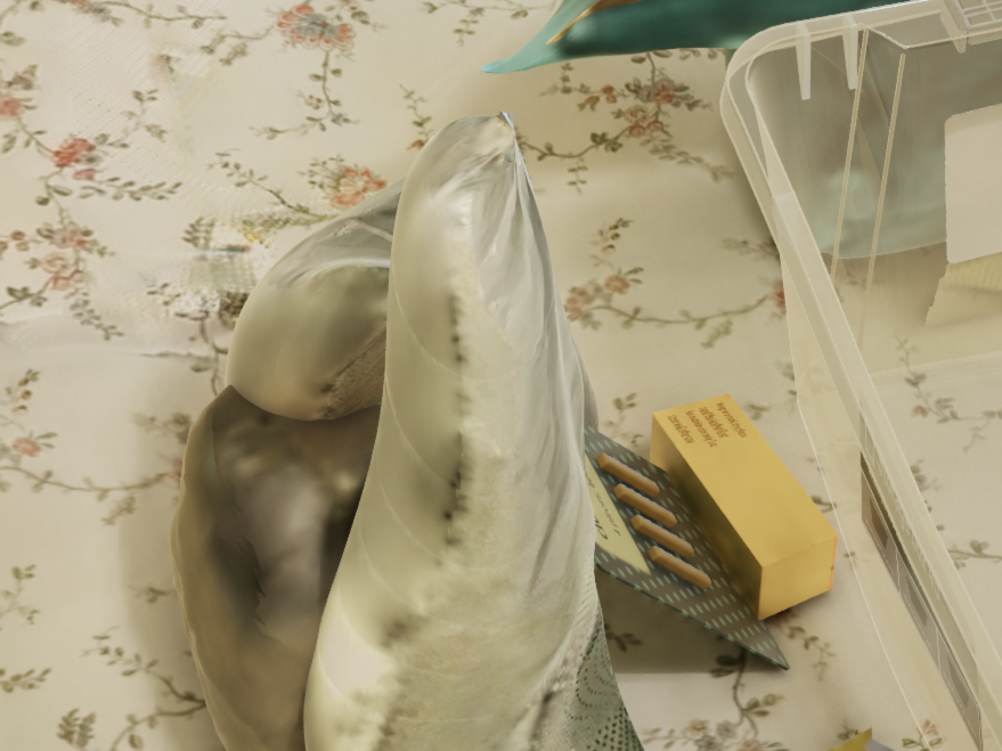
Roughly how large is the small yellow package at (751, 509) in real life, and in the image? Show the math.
Real size ≈ 12.0 cm
Edge pixels: (681, 405), (811, 596)
Size in the image = √((811 - 681)² + (596 - 405)²) = 231 px
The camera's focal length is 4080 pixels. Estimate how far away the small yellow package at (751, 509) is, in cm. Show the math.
Depth = focal length × real size / size in the image = 4080 × 12.0 / 231 = 211.9 cm
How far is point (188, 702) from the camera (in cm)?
201.0
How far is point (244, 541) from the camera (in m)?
1.914
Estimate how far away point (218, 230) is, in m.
2.208
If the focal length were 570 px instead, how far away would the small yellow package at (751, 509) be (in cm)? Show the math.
Depth = focal length × real size / size in the image = 570 × 12.0 / 231 = 29.6 cm
